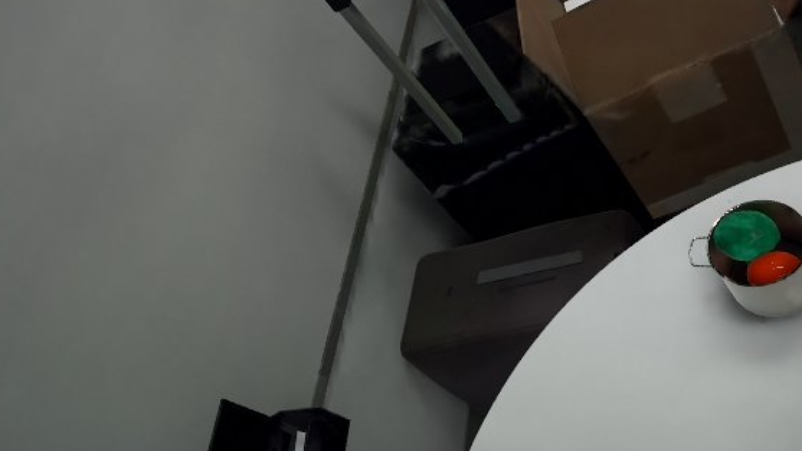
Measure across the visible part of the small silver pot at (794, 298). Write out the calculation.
True size ≈ 10.0 cm
Edges: (736, 299), (790, 207)
Size in the image = √((790 - 736)² + (299 - 207)²) = 107 px
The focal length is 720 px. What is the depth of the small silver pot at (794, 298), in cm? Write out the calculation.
Distance from the camera = focal length × true size / size in the image = 720 × 10.0 / 107 = 67.3 cm
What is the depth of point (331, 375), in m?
1.233
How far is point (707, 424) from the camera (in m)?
0.658
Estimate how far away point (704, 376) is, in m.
0.687
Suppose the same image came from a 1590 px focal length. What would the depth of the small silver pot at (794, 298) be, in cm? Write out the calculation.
Distance from the camera = focal length × true size / size in the image = 1590 × 10.0 / 107 = 148.6 cm
